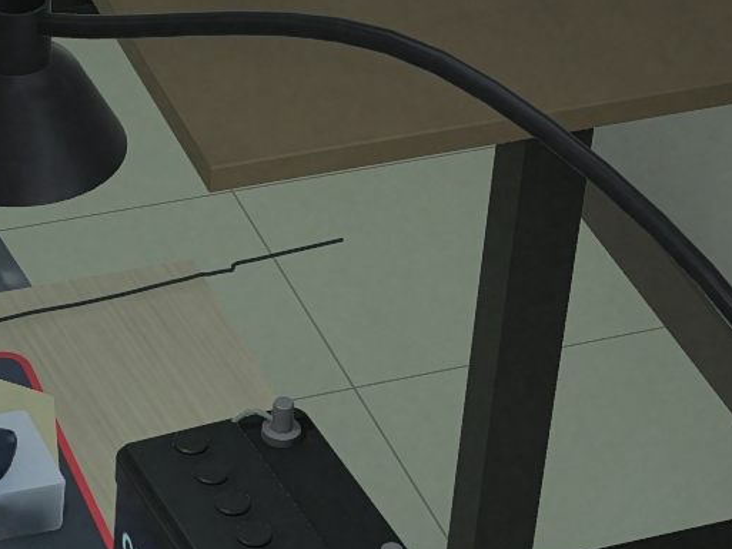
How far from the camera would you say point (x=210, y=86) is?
2.59 metres.
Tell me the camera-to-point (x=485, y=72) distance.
2.64 metres.
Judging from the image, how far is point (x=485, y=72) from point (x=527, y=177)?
0.13 metres.
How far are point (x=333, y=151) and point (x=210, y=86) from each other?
0.14 metres.
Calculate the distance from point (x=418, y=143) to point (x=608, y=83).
0.20 metres.
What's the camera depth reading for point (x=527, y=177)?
2.73 metres.
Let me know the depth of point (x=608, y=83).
2.64 metres.
